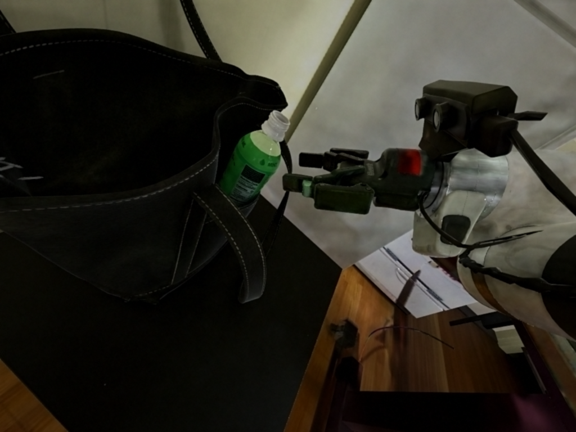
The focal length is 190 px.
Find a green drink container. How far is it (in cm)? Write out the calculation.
Location: (248, 158)
Endpoints: (237, 143), (275, 172)
Span in the image = √((275 - 237)² + (172 - 143)²) = 48 px
Real span ≈ 6.3 cm
Depth = focal length · real span / span in the image = 190 · 6.3 / 48 = 24.9 cm
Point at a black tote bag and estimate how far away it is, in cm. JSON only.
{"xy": [72, 139], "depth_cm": 20.9}
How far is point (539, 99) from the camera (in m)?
0.527
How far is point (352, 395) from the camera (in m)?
0.683
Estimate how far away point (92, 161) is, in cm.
24.5
